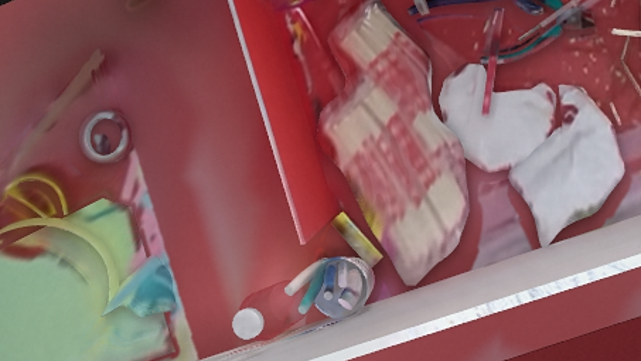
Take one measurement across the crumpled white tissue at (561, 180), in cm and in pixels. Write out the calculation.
Actual size ≈ 16.8 cm
Edges: (536, 224), (602, 112)
Size in the image = sqrt((602 - 536)^2 + (224 - 112)^2) = 130 px
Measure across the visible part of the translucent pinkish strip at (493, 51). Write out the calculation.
Actual size ≈ 14.7 cm
Edges: (486, 115), (499, 7)
Size in the image = sqrt((499 - 486)^2 + (115 - 7)^2) = 109 px
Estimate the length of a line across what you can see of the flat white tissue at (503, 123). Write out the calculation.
Actual size ≈ 14.7 cm
Edges: (440, 106), (548, 136)
Size in the image = sqrt((548 - 440)^2 + (136 - 106)^2) = 112 px
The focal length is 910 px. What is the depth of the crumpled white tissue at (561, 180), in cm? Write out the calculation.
Distance from the camera = focal length * actual size / size in the image = 910 * 16.8 / 130 = 117.6 cm
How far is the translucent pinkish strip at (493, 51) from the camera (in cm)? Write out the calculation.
Distance from the camera = focal length * actual size / size in the image = 910 * 14.7 / 109 = 122.7 cm
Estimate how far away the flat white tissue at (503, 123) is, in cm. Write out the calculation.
Distance from the camera = focal length * actual size / size in the image = 910 * 14.7 / 112 = 119.4 cm
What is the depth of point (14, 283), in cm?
132.7
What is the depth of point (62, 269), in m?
1.31
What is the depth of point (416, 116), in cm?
120.6
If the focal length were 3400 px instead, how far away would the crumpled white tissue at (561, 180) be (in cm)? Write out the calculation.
Distance from the camera = focal length * actual size / size in the image = 3400 * 16.8 / 130 = 439.4 cm
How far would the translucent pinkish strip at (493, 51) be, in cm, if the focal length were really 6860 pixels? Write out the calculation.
Distance from the camera = focal length * actual size / size in the image = 6860 * 14.7 / 109 = 925.2 cm
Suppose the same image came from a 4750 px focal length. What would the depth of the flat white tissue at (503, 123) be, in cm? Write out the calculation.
Distance from the camera = focal length * actual size / size in the image = 4750 * 14.7 / 112 = 623.4 cm
